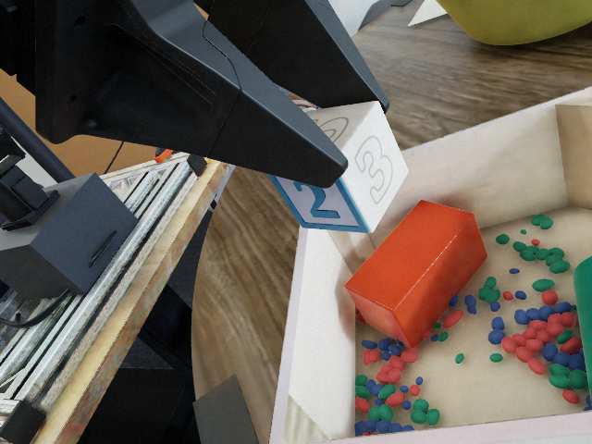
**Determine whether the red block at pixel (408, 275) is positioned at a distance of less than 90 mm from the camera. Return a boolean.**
False

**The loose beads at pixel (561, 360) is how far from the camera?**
161 mm

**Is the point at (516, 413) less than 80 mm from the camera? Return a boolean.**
False

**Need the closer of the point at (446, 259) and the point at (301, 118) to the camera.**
The point at (301, 118)

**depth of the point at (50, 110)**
108 mm

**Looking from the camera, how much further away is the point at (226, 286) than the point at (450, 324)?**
106 mm

